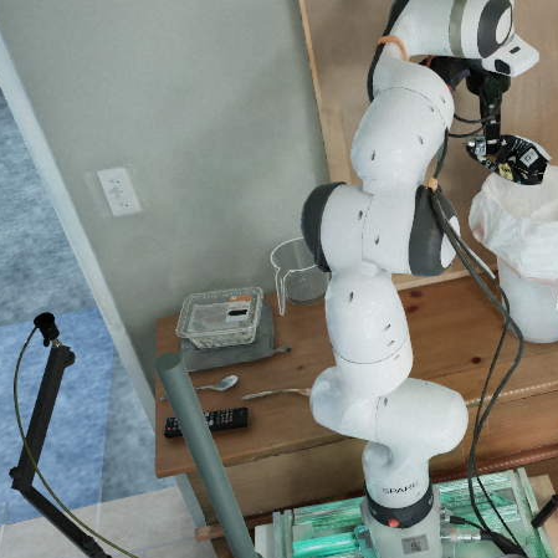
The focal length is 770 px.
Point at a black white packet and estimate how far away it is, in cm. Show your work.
Location: (503, 164)
Opposite edges: (497, 175), (513, 134)
Apparent size = √((513 − 497)² + (175 − 134)²) = 44 px
Physical size ≈ 7.9 cm
Depth = focal length × physical size / apparent size = 770 × 7.9 / 44 = 138.2 cm
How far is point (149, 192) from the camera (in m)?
1.67
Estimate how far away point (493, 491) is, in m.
1.48
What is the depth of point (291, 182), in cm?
172.7
